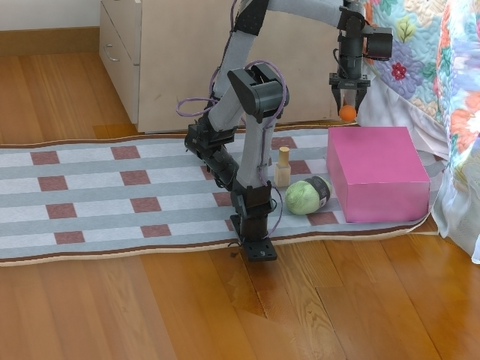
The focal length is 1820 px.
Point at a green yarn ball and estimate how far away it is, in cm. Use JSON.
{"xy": [316, 194], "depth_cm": 441.7}
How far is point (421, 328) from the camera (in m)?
4.039
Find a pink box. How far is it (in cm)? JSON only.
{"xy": [389, 193], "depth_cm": 438.8}
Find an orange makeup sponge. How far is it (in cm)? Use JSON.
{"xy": [351, 115], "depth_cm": 449.8}
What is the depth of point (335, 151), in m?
4.510
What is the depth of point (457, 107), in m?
4.257
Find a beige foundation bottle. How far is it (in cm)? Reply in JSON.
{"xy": [280, 173], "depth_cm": 451.3}
